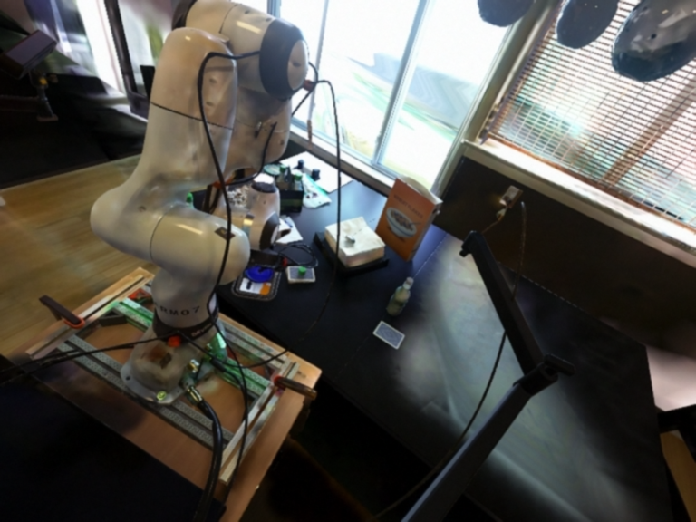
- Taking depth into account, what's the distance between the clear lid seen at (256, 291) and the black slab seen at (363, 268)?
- 38.5 cm.
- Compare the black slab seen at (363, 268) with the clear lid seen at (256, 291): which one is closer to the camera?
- The clear lid.
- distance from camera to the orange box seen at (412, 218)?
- 117.3 cm.
